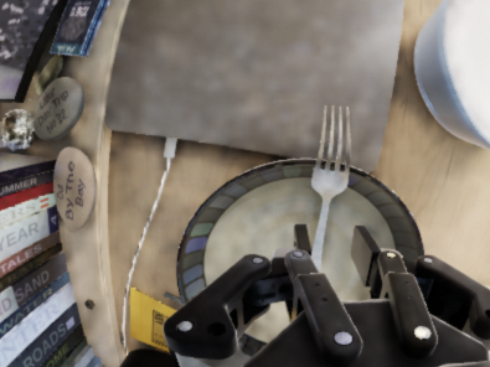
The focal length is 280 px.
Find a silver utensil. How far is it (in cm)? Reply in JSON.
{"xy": [328, 190], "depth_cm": 18.6}
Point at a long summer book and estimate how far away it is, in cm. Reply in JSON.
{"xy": [40, 177], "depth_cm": 21.0}
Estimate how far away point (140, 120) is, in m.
0.22
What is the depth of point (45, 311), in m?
0.22
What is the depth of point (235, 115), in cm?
21.2
